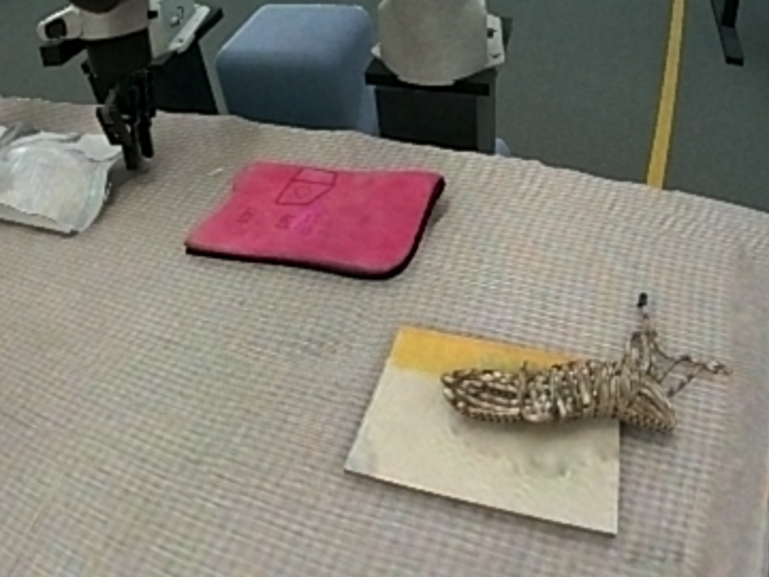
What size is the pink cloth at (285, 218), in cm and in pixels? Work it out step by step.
Actual size ≈ 23.3 cm
Opposite edges: (209, 214), (424, 228)
Apparent size = √((424 - 209)² + (228 - 214)²) = 215 px
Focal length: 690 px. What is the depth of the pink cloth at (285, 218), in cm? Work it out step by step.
Depth = focal length · actual size / apparent size = 690 · 23.3 / 215 = 74.8 cm
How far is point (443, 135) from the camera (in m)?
0.907
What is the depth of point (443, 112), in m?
0.879
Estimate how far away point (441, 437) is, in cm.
51.6
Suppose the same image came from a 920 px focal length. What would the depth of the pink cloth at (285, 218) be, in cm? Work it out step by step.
Depth = focal length · actual size / apparent size = 920 · 23.3 / 215 = 99.7 cm
